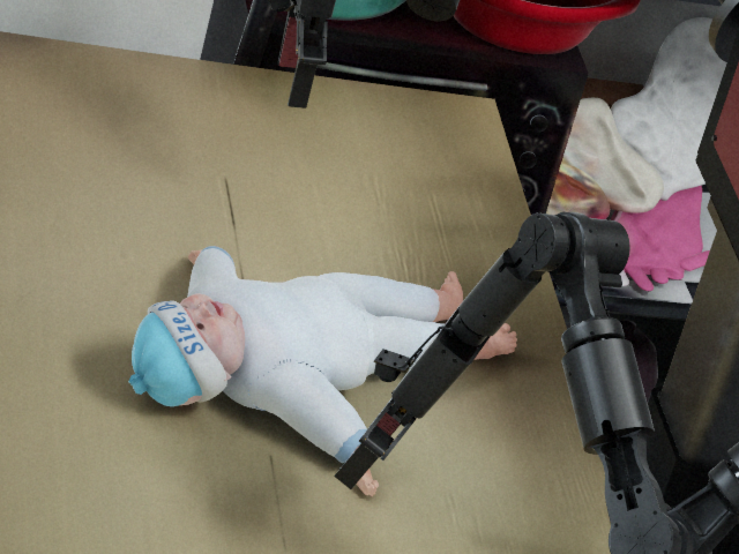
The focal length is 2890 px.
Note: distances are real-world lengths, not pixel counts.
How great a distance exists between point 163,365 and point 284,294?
197 millimetres

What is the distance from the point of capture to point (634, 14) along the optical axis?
451.4 centimetres

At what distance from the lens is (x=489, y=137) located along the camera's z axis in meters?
3.945

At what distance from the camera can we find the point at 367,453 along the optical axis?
118.19 inches

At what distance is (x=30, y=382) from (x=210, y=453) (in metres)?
0.221

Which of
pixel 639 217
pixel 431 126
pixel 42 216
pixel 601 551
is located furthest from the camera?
pixel 639 217

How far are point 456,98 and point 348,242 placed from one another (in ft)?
1.473

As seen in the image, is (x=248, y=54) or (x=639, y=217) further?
(x=639, y=217)

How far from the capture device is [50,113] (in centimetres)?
374.2

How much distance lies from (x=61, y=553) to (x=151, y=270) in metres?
0.564

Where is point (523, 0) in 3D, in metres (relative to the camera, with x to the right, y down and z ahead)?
(0.213, -0.381, 3.984)

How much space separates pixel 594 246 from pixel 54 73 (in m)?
1.176

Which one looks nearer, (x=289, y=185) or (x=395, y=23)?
(x=289, y=185)

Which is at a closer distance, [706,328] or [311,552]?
[311,552]

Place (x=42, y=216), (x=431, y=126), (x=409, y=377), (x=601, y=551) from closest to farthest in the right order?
(x=409, y=377) < (x=601, y=551) < (x=42, y=216) < (x=431, y=126)

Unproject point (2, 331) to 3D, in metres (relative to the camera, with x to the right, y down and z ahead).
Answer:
(-0.421, 0.063, 3.320)

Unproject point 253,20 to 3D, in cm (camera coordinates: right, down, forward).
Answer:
(-15.7, -34.8, 391.7)

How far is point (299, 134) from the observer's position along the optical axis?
3840 millimetres

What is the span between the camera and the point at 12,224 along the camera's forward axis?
3508 mm

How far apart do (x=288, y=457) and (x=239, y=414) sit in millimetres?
86

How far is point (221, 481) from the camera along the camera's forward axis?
3.178m

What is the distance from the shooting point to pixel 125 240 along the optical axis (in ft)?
11.596

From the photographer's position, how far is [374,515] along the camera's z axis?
3190 mm
